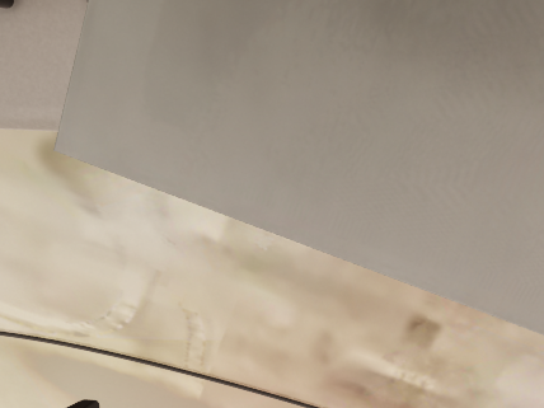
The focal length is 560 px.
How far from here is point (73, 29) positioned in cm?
79.4

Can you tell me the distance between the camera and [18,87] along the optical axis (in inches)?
32.32

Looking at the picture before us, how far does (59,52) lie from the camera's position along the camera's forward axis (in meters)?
0.804

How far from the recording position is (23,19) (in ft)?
2.616

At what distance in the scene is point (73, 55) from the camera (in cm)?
80.2

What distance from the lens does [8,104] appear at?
0.829 metres
